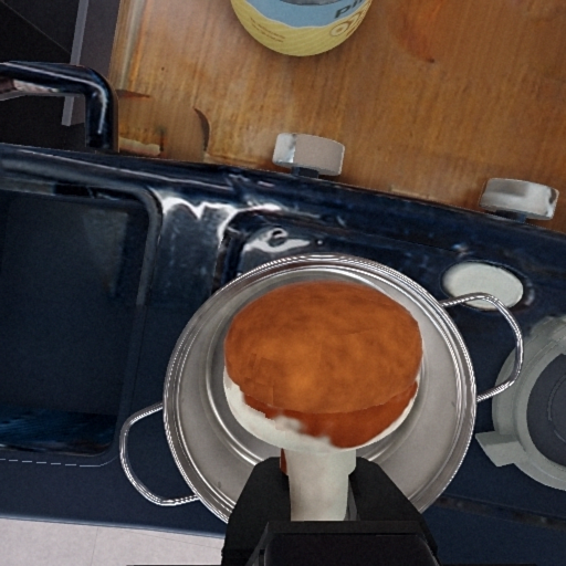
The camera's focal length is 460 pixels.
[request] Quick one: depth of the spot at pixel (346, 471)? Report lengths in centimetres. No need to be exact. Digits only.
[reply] 14
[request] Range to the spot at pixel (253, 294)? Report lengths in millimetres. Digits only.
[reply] 172
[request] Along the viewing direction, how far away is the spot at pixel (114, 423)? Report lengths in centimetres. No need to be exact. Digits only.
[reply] 22
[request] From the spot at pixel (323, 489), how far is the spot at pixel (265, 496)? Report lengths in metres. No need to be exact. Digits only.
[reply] 0.02
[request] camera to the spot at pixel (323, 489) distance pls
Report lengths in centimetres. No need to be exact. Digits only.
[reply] 13
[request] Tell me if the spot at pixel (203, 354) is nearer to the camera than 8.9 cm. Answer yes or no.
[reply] no
